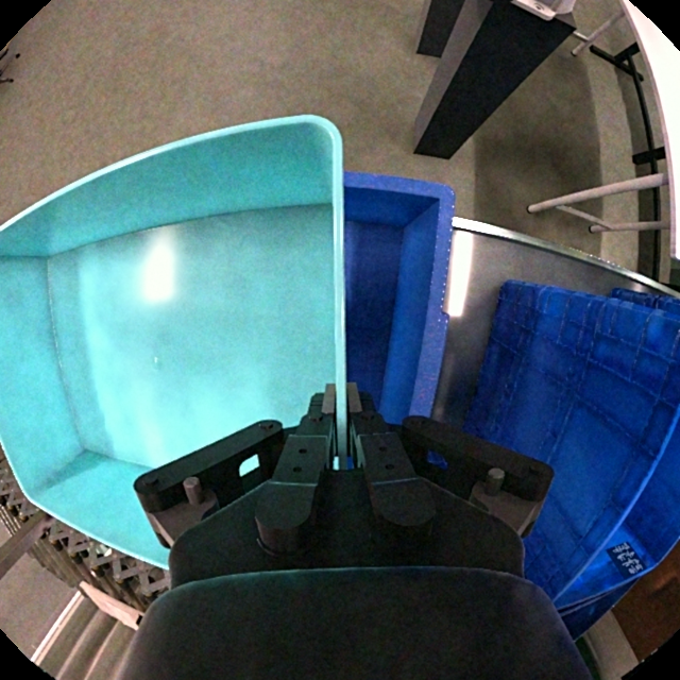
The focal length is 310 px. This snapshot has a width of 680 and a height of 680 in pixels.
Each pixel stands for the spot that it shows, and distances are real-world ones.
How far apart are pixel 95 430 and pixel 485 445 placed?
36.1 centimetres

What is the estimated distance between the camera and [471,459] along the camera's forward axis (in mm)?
84

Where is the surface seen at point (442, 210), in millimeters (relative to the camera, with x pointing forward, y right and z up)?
(260, 96, 121)

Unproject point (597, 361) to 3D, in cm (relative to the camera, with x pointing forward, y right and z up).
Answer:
(29.1, 32.4, -2.7)

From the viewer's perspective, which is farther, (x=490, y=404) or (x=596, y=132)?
(x=596, y=132)

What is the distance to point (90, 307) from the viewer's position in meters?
0.218

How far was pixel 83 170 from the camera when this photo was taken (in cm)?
101.1

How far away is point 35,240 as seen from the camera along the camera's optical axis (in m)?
0.149

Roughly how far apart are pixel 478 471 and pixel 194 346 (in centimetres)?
20.8

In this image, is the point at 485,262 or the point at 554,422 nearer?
the point at 554,422

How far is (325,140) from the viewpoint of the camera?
9.8 cm

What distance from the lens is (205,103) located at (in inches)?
36.91

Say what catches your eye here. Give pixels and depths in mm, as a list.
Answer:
- crate [489,391]: 597 mm

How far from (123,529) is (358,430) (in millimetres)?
226

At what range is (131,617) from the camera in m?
0.618

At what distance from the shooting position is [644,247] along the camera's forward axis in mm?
951

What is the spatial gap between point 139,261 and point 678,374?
0.492 m

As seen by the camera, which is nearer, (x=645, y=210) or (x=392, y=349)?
(x=392, y=349)
